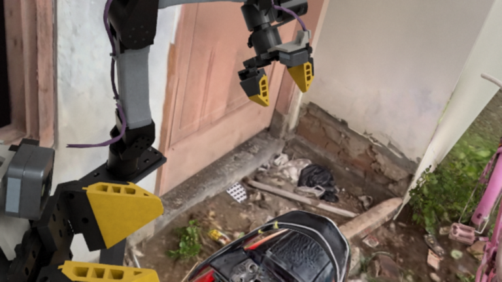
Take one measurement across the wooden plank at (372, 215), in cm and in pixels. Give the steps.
Real span ~ 8.3 cm
Edge pixels: (368, 209), (378, 226)
Apparent span = sqrt((378 - 368)**2 + (226 - 209)**2) = 20 px
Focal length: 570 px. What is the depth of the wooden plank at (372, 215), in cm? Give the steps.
Depth = focal length * real span / apparent span = 570 * 8.3 / 20 = 236.6 cm
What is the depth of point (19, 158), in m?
0.386
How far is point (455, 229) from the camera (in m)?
2.196
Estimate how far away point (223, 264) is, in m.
1.080
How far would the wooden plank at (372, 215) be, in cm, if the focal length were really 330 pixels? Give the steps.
Depth = focal length * real span / apparent span = 330 * 8.3 / 20 = 137.0 cm
